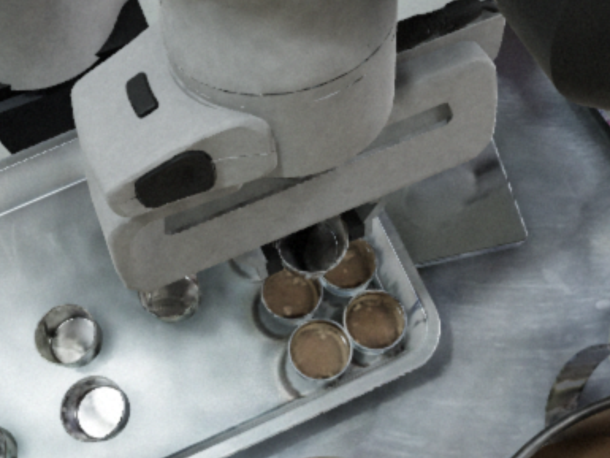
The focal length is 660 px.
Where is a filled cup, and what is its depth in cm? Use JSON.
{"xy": [319, 339], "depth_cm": 44.7}
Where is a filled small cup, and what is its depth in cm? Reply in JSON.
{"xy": [376, 328], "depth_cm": 44.8}
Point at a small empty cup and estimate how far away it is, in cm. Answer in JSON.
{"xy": [67, 338], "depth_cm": 46.8}
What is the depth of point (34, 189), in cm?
50.0
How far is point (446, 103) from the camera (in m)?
0.303
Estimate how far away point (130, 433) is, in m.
0.446
